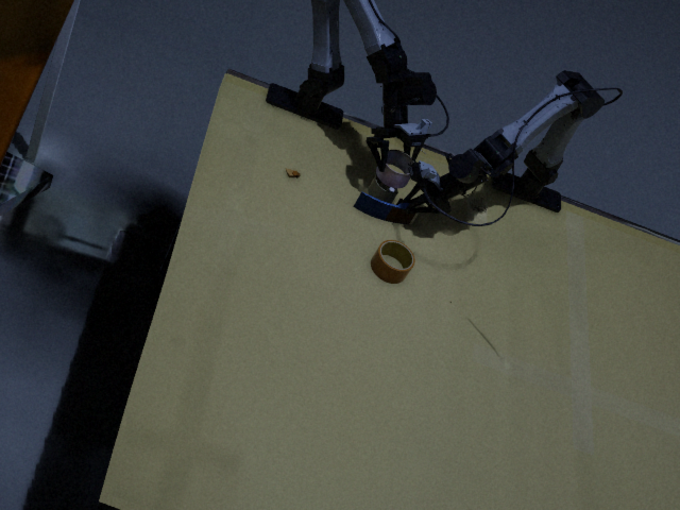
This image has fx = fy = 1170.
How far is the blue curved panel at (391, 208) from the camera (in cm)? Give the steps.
Actual size ≈ 12.7 cm
Edge pixels: (368, 193), (412, 223)
Size in pixels = sqrt((412 - 368)^2 + (223 - 193)^2) = 53 px
Distance = focal length * actual size / size in pixels = 1170 * 12.7 / 53 = 280.4 cm
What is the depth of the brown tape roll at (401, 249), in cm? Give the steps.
Actual size ≈ 10.1 cm
Edge pixels: (380, 279), (404, 244)
Size in pixels = sqrt((404 - 380)^2 + (279 - 244)^2) = 42 px
Distance = focal length * actual size / size in pixels = 1170 * 10.1 / 42 = 281.4 cm
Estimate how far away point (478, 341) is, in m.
2.655
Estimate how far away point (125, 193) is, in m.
3.689
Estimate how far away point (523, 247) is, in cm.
291.7
